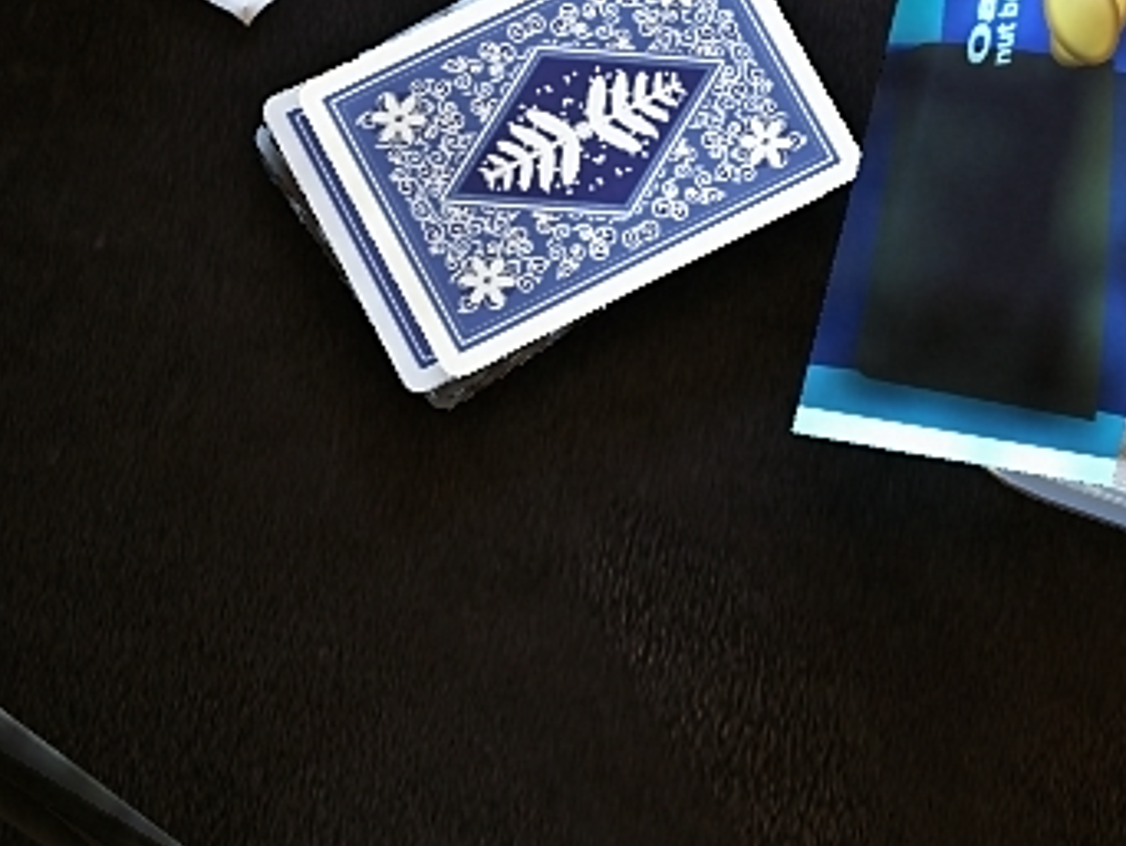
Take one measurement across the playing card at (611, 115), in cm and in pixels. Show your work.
Actual span ~ 8.8 cm
Edges: (372, 236), (789, 27)
Apparent span = sqrt((789 - 372)**2 + (236 - 27)**2) = 466 px
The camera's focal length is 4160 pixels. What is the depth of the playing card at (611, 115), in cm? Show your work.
Distance from the camera = focal length * actual span / apparent span = 4160 * 8.8 / 466 = 78.6 cm
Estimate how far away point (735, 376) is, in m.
0.784
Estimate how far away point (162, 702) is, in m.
0.752
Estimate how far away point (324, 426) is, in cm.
77.1
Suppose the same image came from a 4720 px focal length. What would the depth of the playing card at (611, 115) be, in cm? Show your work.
Distance from the camera = focal length * actual span / apparent span = 4720 * 8.8 / 466 = 89.1 cm
